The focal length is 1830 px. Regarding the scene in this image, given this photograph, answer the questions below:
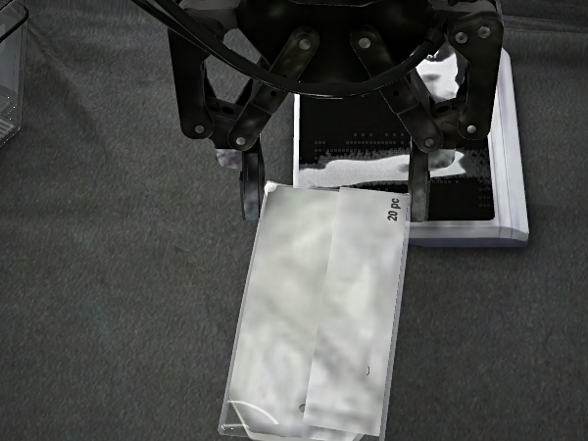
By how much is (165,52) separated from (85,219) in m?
0.14

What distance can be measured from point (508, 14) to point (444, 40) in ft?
0.93

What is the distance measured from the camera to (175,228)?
94.7cm

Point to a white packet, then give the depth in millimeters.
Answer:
[337, 362], 764 millimeters

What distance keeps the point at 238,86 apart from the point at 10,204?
148 millimetres

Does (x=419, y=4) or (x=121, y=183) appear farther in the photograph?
(x=121, y=183)

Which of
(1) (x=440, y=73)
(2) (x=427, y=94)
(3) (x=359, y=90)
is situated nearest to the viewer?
(3) (x=359, y=90)

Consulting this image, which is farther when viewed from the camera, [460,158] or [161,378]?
[460,158]

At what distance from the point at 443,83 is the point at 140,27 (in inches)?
7.32

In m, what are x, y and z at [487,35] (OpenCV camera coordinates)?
(0.081, -0.077, 0.768)

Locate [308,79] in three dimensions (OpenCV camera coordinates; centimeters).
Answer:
(0.6, -6.0, 78.6)

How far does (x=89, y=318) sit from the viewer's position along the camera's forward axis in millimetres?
908

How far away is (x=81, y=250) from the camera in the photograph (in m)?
0.94

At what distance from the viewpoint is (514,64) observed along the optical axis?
1.03m

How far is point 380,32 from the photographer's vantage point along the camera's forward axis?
2.533 ft

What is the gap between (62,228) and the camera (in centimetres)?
95.2

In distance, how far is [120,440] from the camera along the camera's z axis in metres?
0.85

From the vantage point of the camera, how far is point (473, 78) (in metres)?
0.78
